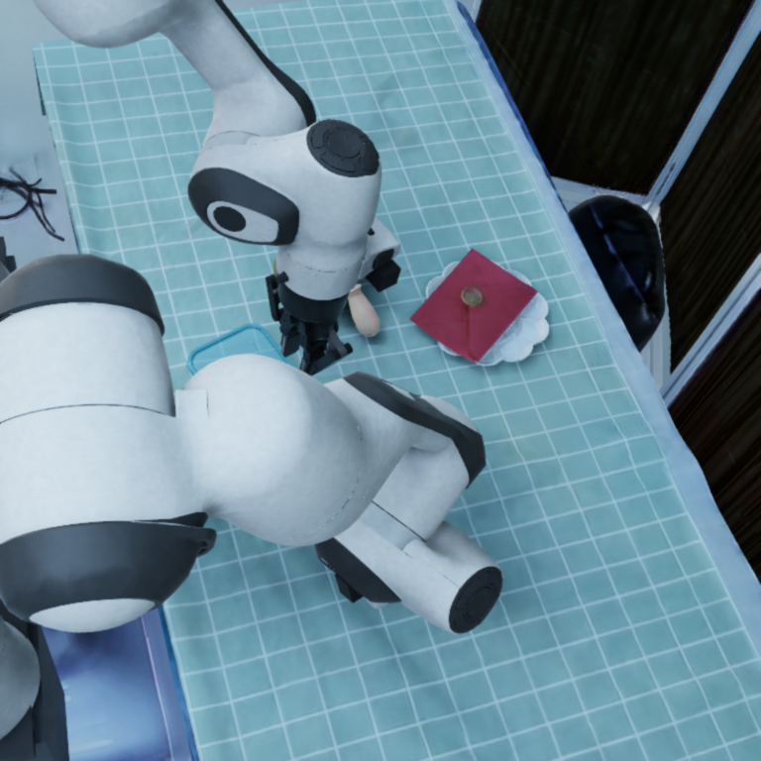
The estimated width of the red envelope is 11 cm.
